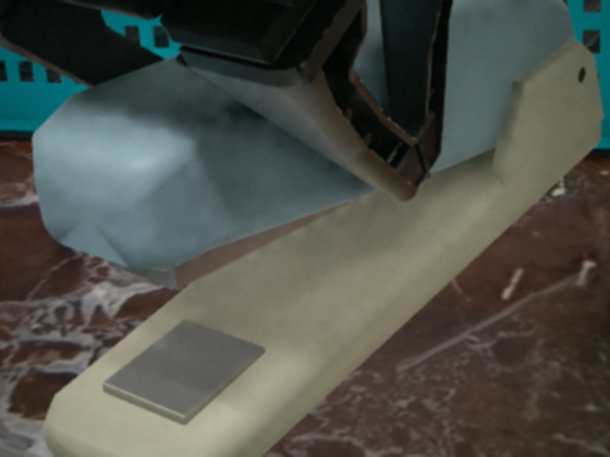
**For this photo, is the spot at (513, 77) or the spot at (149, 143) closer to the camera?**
the spot at (149, 143)

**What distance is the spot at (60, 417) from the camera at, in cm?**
approx. 25.4 cm

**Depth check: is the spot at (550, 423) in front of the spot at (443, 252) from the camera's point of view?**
nope

